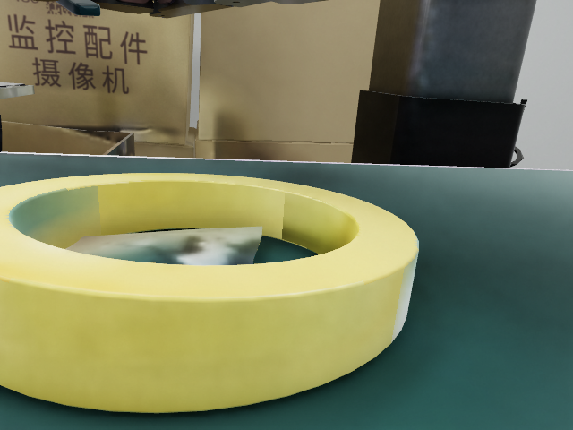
Q1. Report the depth value at the yellow tape roll near 133,312.
A1. The camera is 0.064 metres from the yellow tape roll near 133,312.

Q2. What is the Euclidean distance between the yellow tape roll near 133,312 and point 83,193?
A2. The distance is about 0.078 metres.

Q3. Can you tell how far point 83,193 is from the camera?
A3. Maybe 0.129 metres.

Q4. Camera distance of point 55,391?
A4. Approximately 0.070 metres.

Q5. Point 80,298 vs point 352,57: is the first one farther from the camera? (yes/no)
A5. No

Q6. Point 344,225 or point 233,223, which one's closer?
A6. That would be point 344,225.

Q7. Need depth of point 42,267 from the camera.
A7. That's 0.070 metres.

Q8. Any idea how far point 233,223 is from point 80,298?
A8. approx 0.090 metres

